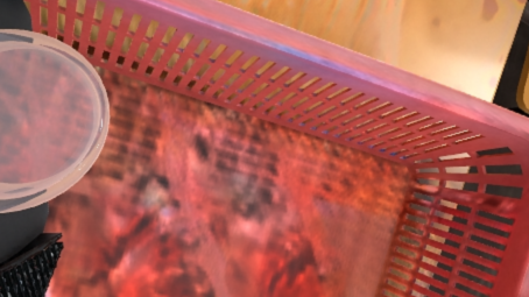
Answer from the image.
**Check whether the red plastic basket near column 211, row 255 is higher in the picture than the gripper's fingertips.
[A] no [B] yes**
A

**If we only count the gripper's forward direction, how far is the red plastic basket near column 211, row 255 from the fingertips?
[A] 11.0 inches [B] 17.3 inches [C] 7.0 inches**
C

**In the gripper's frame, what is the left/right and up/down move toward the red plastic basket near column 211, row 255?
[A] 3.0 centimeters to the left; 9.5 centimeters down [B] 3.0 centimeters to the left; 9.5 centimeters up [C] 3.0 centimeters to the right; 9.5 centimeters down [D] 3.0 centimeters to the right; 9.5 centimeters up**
C

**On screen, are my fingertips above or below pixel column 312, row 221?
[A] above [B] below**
A

